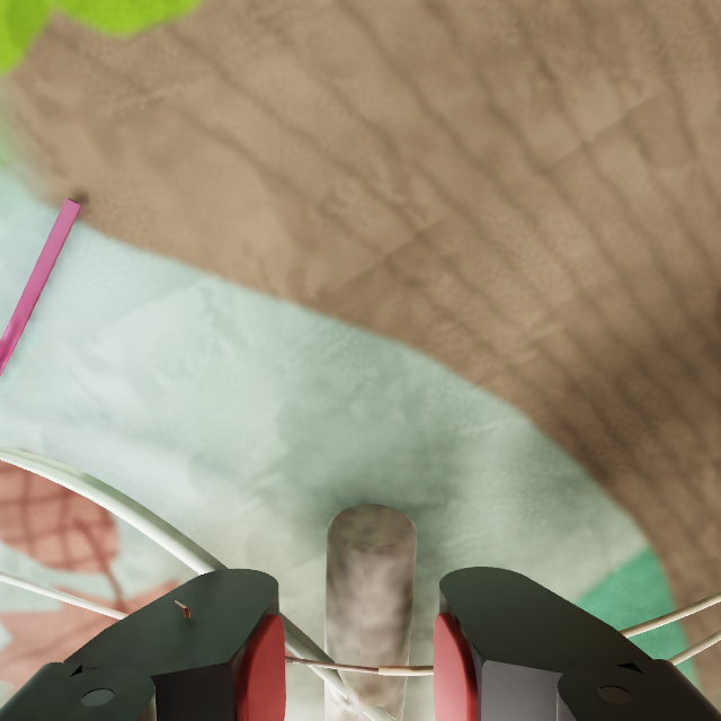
the pink strip at (x=59, y=240) distance to camera (m)	0.192
3D distance between the spot at pixel (x=661, y=375) and the pink strip at (x=59, y=240) (m)	0.165
the spot at pixel (x=421, y=58) distance to camera (m)	0.181
the spot at pixel (x=421, y=58) to the spot at pixel (x=215, y=420) dist (m)	0.110
depth at the spot at pixel (x=215, y=420) (m)	0.211
